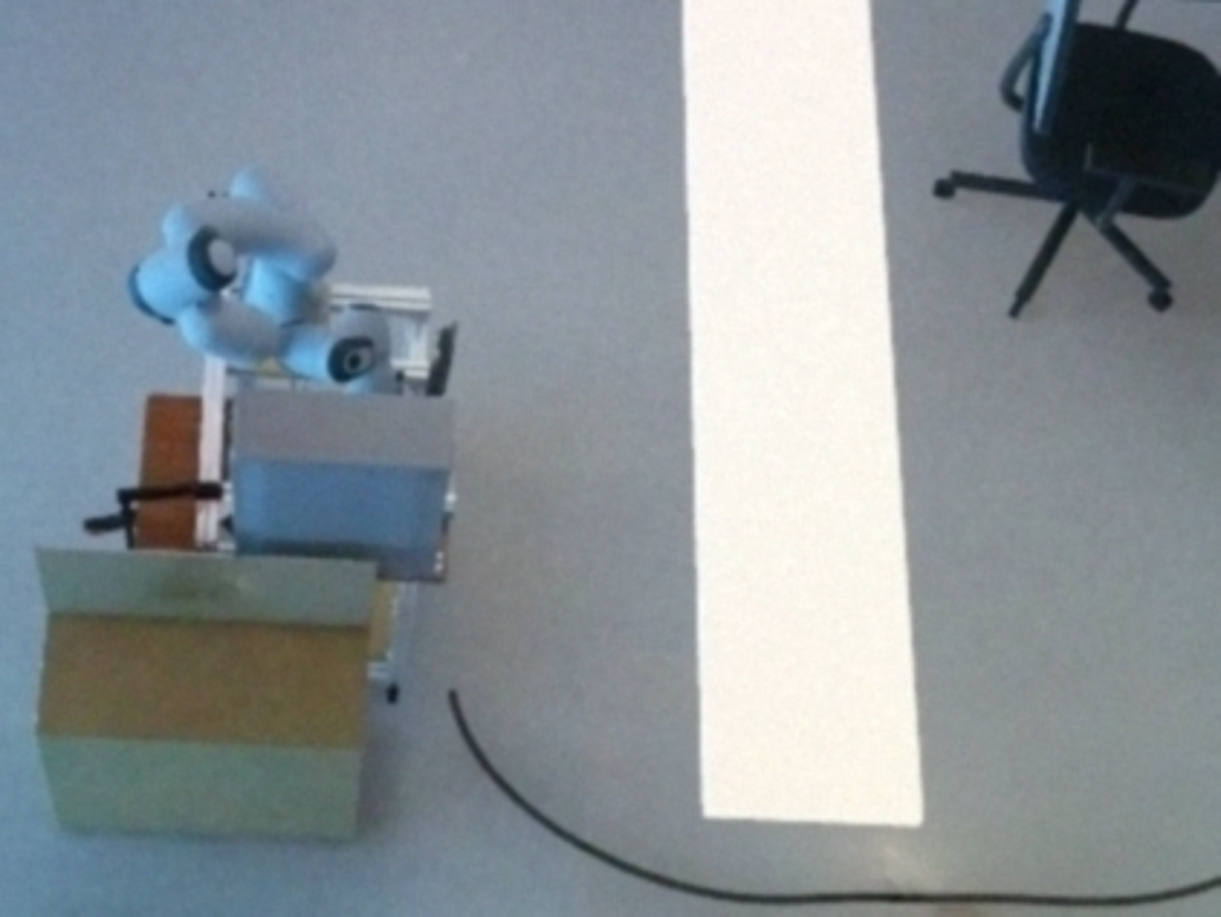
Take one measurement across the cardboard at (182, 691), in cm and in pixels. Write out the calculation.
Actual span ≈ 62.5 cm
Edge pixels: (40, 685), (366, 700)
Apparent span = sqrt((366 - 40)^2 + (700 - 685)^2) = 326 px
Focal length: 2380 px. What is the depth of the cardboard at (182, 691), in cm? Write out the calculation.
Distance from the camera = focal length * actual span / apparent span = 2380 * 62.5 / 326 = 456.3 cm
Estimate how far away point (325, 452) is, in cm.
413.6
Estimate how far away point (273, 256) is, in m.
4.36
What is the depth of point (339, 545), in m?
4.44
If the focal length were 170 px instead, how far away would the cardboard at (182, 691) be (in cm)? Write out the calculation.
Distance from the camera = focal length * actual span / apparent span = 170 * 62.5 / 326 = 32.6 cm
